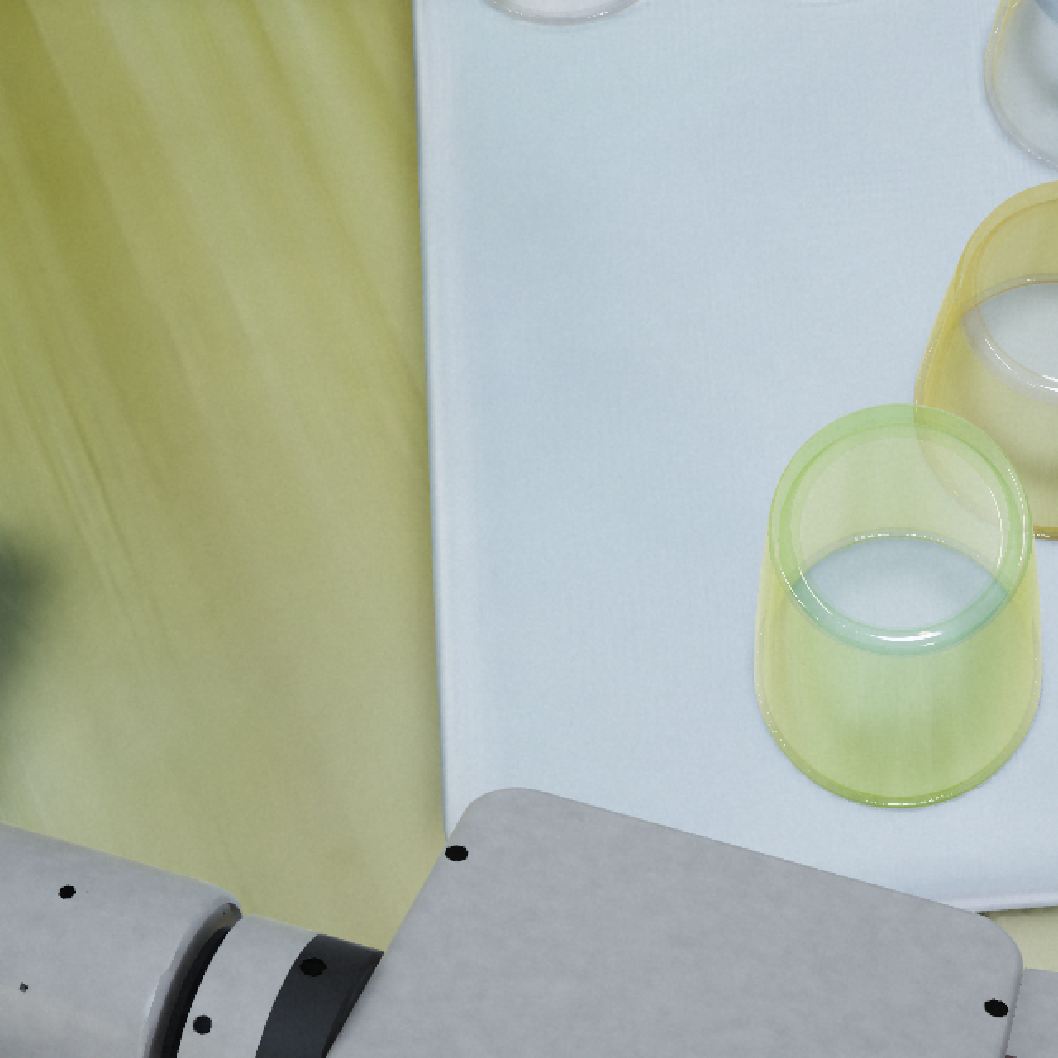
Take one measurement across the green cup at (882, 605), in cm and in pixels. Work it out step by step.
Physical span ≈ 6.8 cm
Endpoints: (757, 605), (1041, 605)
Span in pixels = 1041 - 757 = 284 px
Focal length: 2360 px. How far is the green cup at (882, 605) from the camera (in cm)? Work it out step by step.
Distance = focal length × physical span / span in pixels = 2360 × 6.8 / 284 = 56.5 cm
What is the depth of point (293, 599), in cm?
69.8
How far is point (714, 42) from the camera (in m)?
0.733
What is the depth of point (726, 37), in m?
0.733
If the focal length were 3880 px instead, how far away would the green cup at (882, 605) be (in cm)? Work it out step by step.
Distance = focal length × physical span / span in pixels = 3880 × 6.8 / 284 = 92.9 cm
